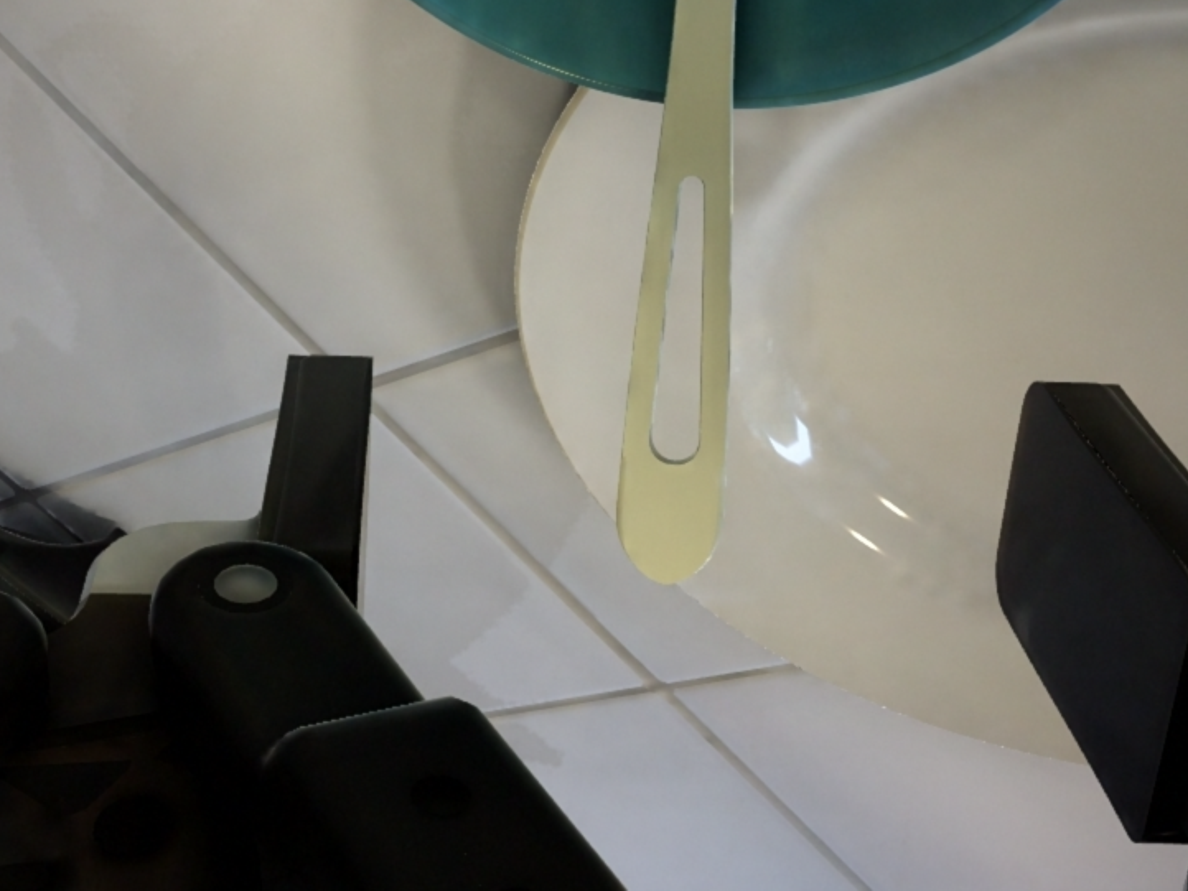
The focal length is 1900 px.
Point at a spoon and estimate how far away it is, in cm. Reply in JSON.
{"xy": [666, 545], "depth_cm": 22.6}
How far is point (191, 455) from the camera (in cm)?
42.5
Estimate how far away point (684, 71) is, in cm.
21.4
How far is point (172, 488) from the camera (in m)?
0.438
